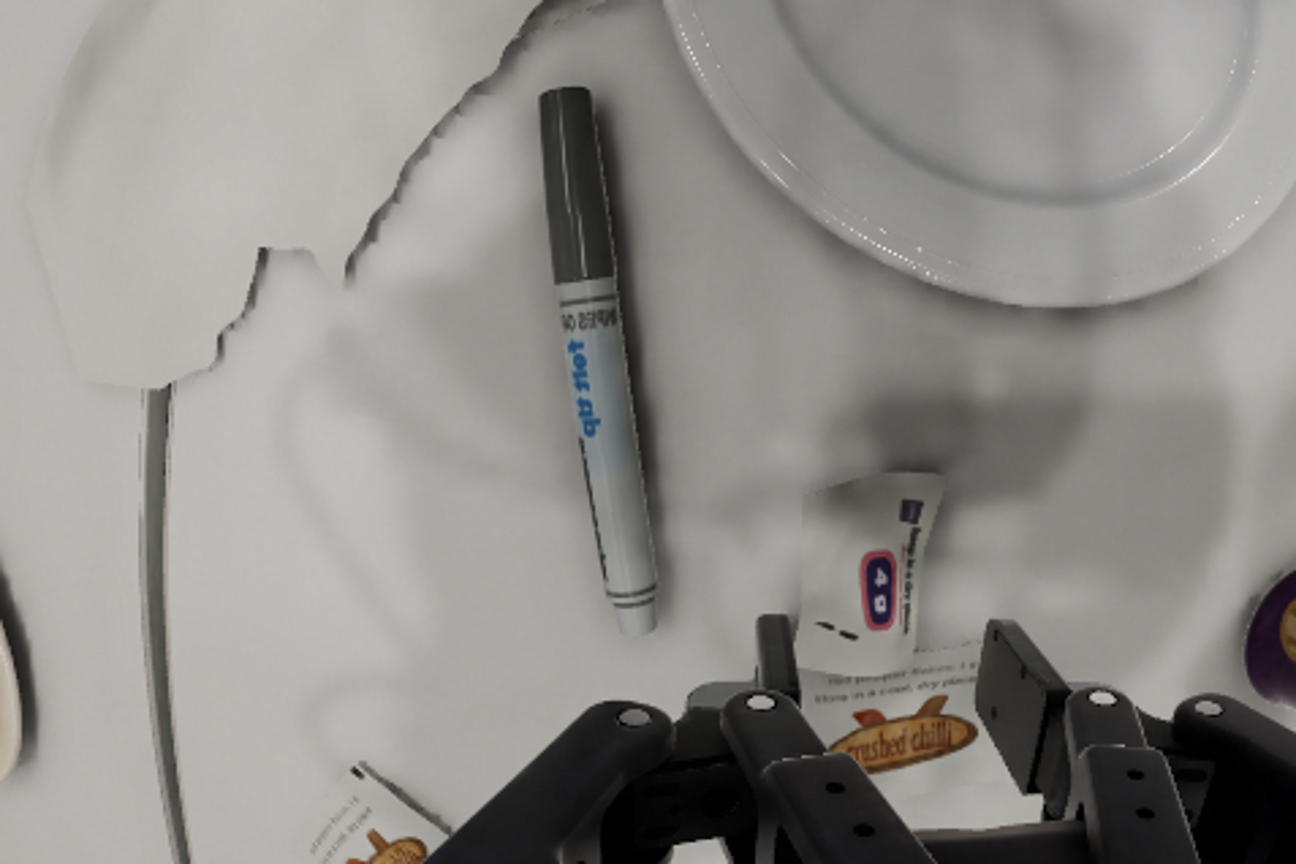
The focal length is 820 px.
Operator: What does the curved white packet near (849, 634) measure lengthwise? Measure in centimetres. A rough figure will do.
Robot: 5 centimeters
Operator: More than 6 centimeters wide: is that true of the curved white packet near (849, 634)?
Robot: no
